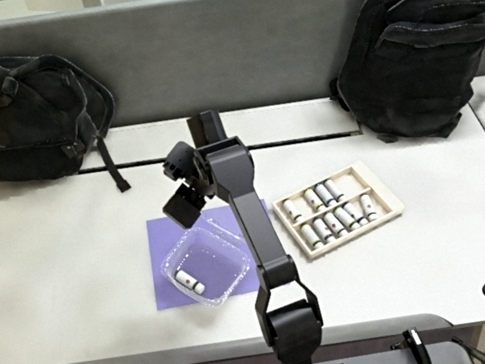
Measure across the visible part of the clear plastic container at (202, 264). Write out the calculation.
Real size ≈ 17.8 cm
Edges: (184, 292), (228, 236)
Size in the image = √((228 - 184)² + (292 - 236)²) = 71 px
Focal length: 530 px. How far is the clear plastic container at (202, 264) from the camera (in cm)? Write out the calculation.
Distance from the camera = focal length × real size / size in the image = 530 × 17.8 / 71 = 132.9 cm
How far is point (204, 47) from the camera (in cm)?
148.0
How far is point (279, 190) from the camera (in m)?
1.454
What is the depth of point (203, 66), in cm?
153.1
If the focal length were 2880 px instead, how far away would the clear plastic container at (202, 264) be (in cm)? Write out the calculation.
Distance from the camera = focal length × real size / size in the image = 2880 × 17.8 / 71 = 722.0 cm
